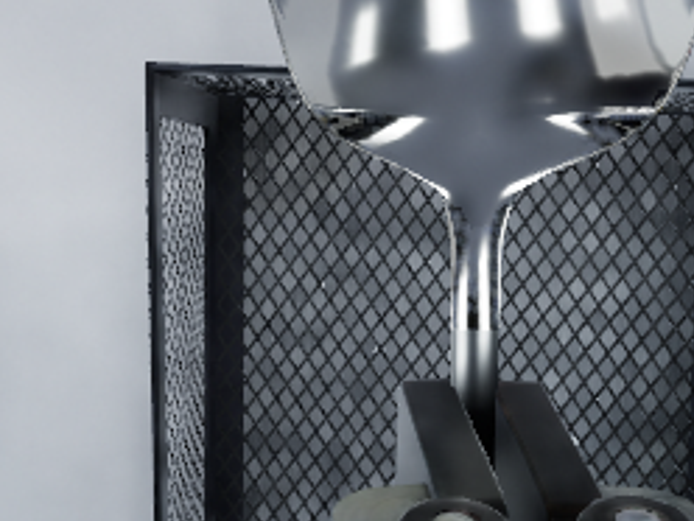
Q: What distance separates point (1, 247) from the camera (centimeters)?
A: 25.6 cm
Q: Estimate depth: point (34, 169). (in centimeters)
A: 25.4 cm
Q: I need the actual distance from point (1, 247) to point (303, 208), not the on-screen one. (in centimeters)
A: 6.5 cm
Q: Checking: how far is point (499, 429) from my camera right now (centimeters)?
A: 16.2 cm
